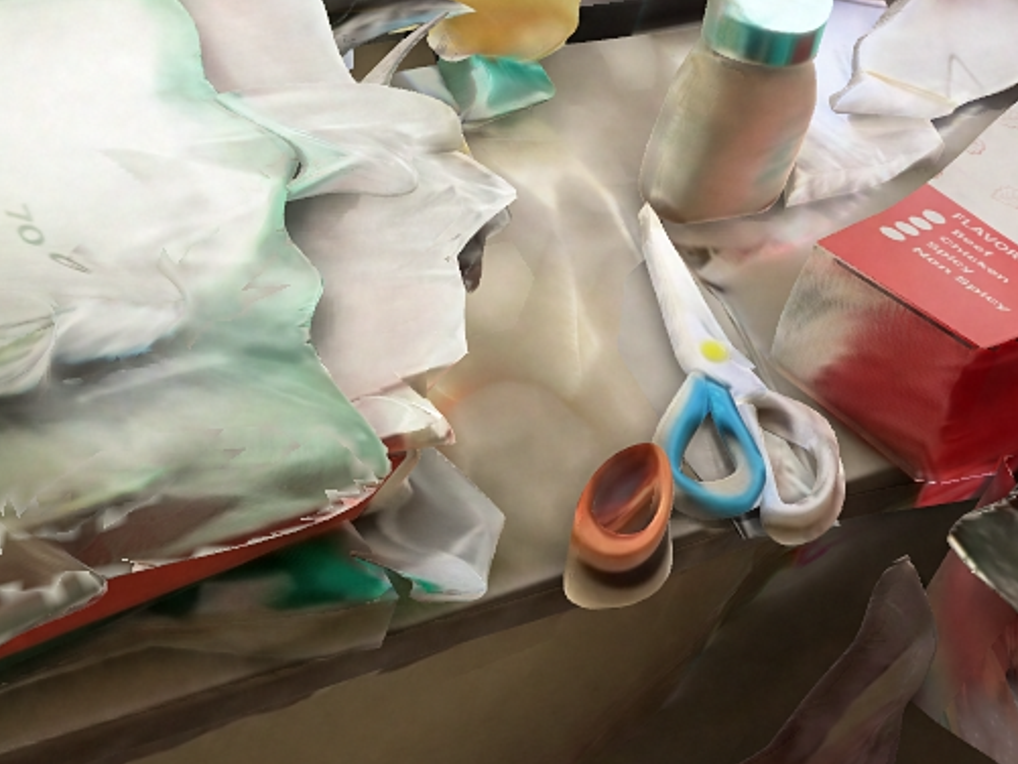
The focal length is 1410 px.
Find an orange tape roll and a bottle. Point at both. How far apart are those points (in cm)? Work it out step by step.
Orange tape roll: at (626, 521), depth ≈ 44.1 cm
Bottle: at (716, 108), depth ≈ 51.3 cm
Difference across the image ≈ 14.2 cm
Depth difference = 51.3 - 44.1 = 7.2 cm
Straight-line distance = √(difference across the image² + depth difference²) = √(14.2² + 7.2²) = 15.9 cm
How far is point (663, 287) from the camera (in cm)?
51.5
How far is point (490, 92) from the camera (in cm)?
56.8
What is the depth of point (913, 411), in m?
0.46
